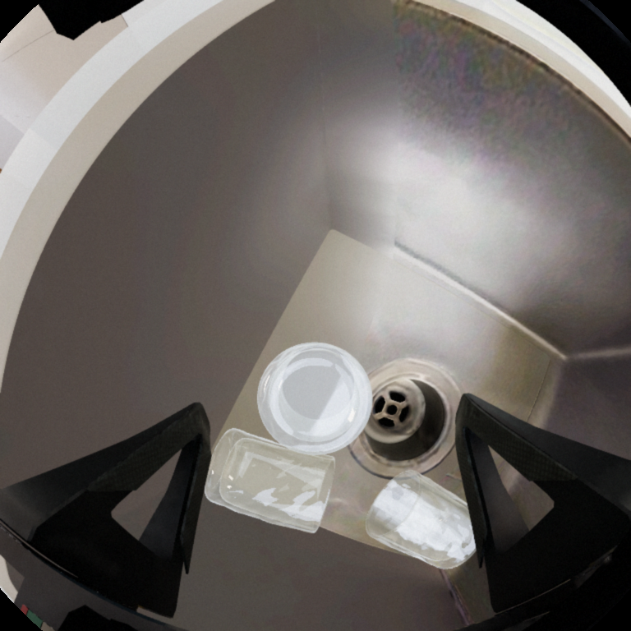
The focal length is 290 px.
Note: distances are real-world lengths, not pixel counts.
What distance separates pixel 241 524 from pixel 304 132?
27.8 cm

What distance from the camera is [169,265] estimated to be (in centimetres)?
9.5

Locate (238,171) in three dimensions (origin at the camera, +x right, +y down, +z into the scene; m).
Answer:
(-0.031, -0.058, 0.104)

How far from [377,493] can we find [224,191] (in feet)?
0.877

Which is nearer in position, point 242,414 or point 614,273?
point 614,273

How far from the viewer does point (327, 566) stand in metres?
0.174

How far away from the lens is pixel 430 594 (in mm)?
161

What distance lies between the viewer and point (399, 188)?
0.168 meters

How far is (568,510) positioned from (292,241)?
0.197 metres

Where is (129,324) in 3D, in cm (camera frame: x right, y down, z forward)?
(-6.6, 0.3, 8.8)

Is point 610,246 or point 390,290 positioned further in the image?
point 390,290

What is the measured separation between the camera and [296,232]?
192 mm

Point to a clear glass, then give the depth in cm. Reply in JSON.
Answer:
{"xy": [277, 480], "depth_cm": 17.6}

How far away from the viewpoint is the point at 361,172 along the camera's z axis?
0.171 meters

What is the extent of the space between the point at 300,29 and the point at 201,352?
16.5 cm

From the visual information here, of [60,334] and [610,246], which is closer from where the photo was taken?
[60,334]

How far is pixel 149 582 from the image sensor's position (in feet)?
0.152

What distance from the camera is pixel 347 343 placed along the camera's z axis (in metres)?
0.249
